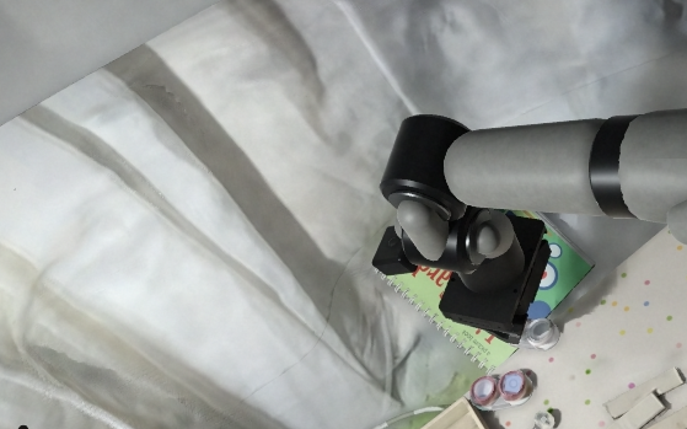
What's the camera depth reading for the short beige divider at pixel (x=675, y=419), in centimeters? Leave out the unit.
83.7
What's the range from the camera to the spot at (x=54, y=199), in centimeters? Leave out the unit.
88.8
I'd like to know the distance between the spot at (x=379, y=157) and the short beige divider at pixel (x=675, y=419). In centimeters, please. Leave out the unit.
37.9
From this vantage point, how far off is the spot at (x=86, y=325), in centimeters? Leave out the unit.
97.0
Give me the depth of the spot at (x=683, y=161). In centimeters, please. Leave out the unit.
58.5
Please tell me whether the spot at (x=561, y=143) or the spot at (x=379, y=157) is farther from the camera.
spot at (x=379, y=157)
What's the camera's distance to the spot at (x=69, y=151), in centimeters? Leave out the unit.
89.4
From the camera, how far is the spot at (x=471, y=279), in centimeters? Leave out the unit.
85.4
